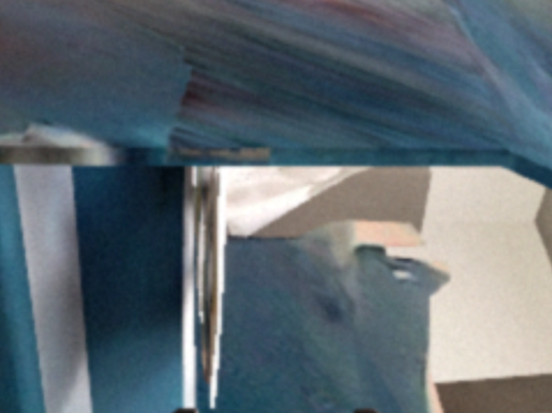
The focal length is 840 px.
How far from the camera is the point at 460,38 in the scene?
0.12 m

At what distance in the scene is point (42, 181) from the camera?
14.0 centimetres

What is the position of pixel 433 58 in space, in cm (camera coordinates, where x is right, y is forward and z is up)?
(2.2, 11.6, 2.0)

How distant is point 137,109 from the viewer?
10.0 cm

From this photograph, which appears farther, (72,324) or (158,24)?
(72,324)

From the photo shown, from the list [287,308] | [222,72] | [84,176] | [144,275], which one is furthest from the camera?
[287,308]

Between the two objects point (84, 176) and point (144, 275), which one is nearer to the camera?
point (84, 176)

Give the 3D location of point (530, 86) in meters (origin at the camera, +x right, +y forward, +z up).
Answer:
(0.036, 0.121, 0.017)

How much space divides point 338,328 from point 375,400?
0.134 feet

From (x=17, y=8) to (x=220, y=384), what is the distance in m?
0.23

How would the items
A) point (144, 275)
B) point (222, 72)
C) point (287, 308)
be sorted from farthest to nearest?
1. point (287, 308)
2. point (144, 275)
3. point (222, 72)

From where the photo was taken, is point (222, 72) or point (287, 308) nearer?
point (222, 72)

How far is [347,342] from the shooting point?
0.34m

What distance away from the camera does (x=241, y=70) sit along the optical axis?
11.0cm

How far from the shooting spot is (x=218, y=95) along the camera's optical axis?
10.4 centimetres

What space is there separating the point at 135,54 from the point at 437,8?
50mm

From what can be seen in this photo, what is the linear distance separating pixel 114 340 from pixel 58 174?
5.8 cm

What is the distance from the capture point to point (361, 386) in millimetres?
325

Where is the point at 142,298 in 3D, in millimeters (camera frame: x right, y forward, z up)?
(-32, 197, -22)

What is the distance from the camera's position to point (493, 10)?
0.15m

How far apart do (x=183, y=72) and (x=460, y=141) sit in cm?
3.7

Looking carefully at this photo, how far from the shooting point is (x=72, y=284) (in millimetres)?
169

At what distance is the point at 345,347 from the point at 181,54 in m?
0.25
